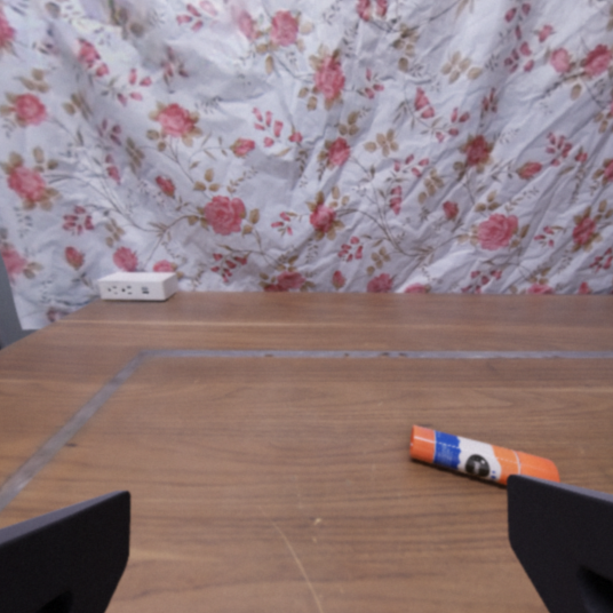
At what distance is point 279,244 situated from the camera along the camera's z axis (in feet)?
1.969

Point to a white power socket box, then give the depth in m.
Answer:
(133, 280), 0.586 m

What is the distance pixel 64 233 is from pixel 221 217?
32.7 centimetres

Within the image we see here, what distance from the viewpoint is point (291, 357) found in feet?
1.377

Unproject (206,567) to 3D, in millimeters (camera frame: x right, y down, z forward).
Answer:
(-65, 165, 195)

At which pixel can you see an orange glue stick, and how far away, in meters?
(424, 438), 0.261 meters

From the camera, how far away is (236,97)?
0.484 m

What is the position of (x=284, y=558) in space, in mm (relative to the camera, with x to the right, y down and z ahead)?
(-16, 163, 201)

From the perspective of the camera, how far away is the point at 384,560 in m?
0.202

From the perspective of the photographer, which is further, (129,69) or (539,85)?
(539,85)

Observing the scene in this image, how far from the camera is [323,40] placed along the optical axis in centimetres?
45.5

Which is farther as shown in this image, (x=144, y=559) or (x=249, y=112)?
(x=249, y=112)

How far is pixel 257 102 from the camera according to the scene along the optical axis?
492 mm

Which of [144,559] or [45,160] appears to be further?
[45,160]

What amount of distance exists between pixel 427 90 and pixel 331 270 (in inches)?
15.36

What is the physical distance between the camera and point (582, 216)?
62.8 centimetres

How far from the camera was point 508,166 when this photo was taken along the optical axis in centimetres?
58.5

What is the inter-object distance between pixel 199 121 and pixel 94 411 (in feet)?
1.608

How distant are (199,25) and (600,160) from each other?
0.817m
